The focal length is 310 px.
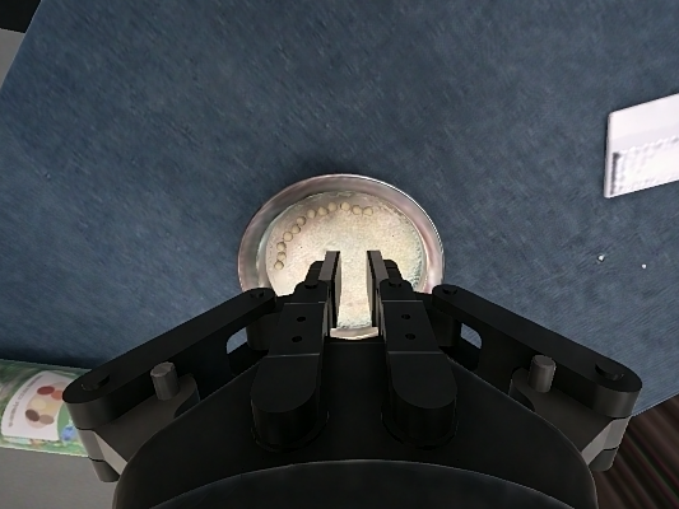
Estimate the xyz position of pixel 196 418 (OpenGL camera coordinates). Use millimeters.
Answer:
(-28, -33, -64)

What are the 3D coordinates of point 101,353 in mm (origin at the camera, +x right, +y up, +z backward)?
(-220, -92, -305)

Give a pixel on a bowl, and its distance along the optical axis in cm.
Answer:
(257,229), 19.7 cm

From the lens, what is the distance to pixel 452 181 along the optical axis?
8.62 inches

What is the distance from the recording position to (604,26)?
175 millimetres

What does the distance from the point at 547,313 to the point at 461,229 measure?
11.8cm

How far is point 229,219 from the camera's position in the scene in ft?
0.79

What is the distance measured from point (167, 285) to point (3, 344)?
0.18 meters

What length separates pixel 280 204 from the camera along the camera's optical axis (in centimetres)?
18.9

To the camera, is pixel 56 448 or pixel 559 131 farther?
pixel 56 448

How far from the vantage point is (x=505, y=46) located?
0.18 metres

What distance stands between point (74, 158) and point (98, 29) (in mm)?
84

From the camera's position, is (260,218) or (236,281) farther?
(236,281)

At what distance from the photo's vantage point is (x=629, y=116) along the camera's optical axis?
19.0 centimetres

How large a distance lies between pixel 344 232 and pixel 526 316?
184 mm

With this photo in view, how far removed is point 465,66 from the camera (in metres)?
0.19

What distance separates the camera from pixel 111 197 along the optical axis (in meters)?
0.24

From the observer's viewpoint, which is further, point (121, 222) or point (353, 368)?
point (121, 222)

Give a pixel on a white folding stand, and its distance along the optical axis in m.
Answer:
(661, 157), 0.200 m
